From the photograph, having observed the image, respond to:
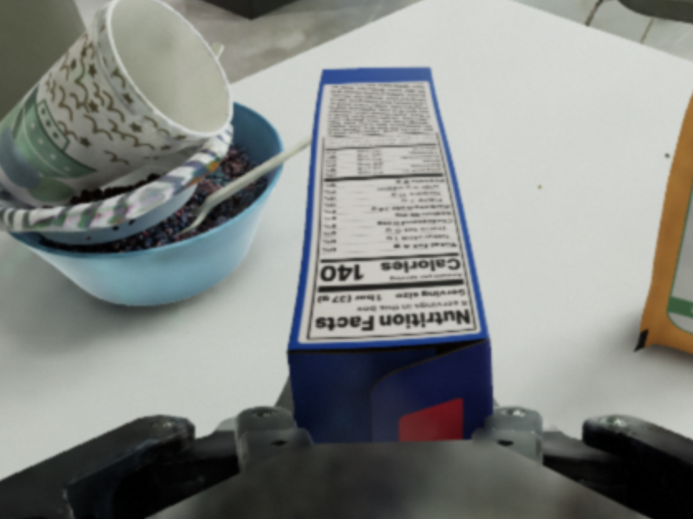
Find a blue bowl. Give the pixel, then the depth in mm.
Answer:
[220, 250], 435 mm

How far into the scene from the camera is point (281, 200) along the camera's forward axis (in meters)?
0.54

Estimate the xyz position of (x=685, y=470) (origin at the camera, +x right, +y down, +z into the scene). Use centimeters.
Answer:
(5.6, 3.5, 12.2)

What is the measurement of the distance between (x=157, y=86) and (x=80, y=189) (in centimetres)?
7.8

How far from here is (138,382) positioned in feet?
1.38

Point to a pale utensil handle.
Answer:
(219, 199)

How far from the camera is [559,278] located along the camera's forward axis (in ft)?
1.54

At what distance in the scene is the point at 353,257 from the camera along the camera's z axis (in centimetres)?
16.3

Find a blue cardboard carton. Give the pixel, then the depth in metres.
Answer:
(409, 306), 0.147 metres

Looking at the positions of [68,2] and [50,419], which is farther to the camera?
[68,2]

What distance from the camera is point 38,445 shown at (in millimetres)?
393

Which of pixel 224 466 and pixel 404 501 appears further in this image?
pixel 224 466

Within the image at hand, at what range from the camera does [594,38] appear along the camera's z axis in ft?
2.35

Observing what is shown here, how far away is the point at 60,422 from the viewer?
1.322 ft

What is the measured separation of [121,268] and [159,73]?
0.12m

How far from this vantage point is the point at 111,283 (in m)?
0.43

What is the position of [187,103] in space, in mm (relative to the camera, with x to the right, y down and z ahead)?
(-96, -95, 451)

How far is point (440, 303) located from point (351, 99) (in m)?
0.11

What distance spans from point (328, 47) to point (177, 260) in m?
0.38

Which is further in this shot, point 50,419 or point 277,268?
point 277,268

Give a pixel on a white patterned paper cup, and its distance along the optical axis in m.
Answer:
(73, 99), 0.388 m
